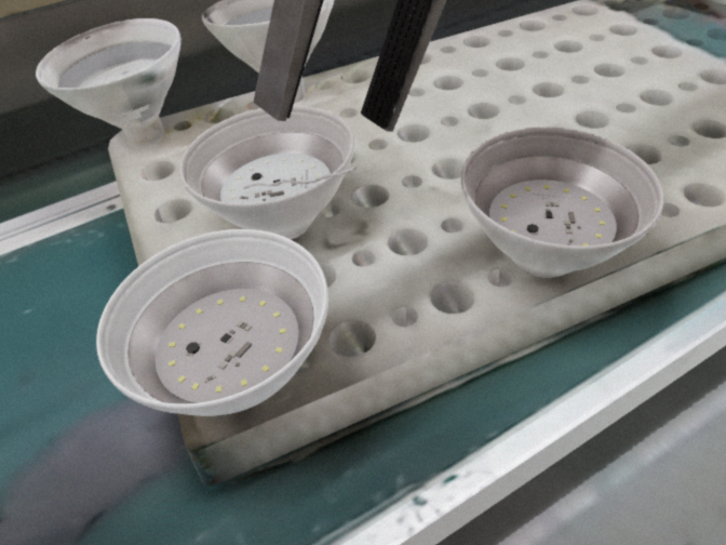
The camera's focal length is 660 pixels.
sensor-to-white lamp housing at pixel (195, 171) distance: 18 inches
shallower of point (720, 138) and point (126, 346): point (126, 346)
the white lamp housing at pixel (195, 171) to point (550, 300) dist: 10 inches
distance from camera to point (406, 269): 18 inches
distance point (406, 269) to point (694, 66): 15 inches
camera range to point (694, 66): 24 inches
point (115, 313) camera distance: 14 inches
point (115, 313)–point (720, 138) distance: 19 inches
